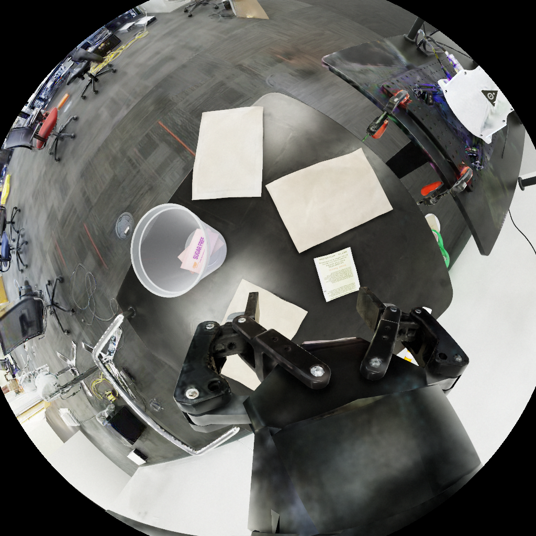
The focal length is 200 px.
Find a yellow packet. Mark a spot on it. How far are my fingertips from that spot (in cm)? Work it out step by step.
Where the fingertips would meet: pixel (307, 294), depth ~ 17.1 cm
Yellow packet: pixel (331, 279), depth ~ 27.5 cm
Forward = object depth - fingertip depth = 27.5 - 17.1 = 10.4 cm
Right of the fingertips ~ 5.6 cm
Down from the fingertips ~ -0.7 cm
Straight-line distance = sqrt(forward**2 + right**2 + down**2) = sqrt(10.4**2 + 5.6**2 + (-0.7)**2) = 11.8 cm
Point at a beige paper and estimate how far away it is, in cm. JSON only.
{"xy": [336, 191], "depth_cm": 26.3}
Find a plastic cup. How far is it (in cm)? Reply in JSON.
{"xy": [154, 274], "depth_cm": 20.6}
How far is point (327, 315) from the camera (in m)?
0.284
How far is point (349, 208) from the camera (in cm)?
26.5
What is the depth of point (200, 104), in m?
1.220
